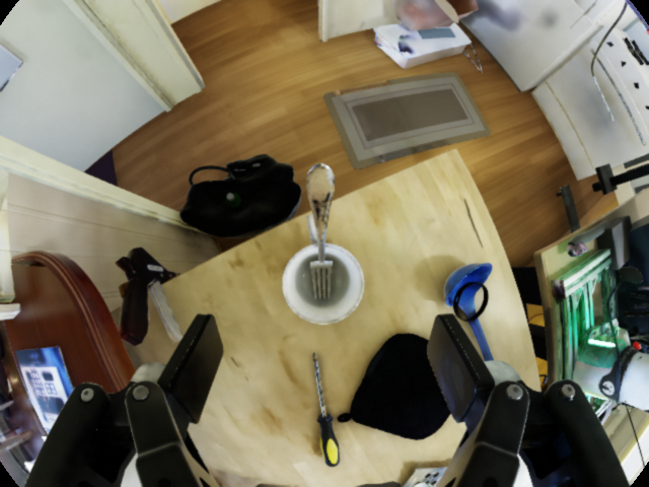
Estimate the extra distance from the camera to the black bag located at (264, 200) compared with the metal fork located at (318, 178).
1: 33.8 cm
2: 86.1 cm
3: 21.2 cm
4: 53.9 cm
2
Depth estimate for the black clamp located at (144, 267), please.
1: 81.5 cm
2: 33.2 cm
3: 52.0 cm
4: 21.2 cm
2
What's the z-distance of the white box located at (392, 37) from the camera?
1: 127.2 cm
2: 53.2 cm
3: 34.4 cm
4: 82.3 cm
1
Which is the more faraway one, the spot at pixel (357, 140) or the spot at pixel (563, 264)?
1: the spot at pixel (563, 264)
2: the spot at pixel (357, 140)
2
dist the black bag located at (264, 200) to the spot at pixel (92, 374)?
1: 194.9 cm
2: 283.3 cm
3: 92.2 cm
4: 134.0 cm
3
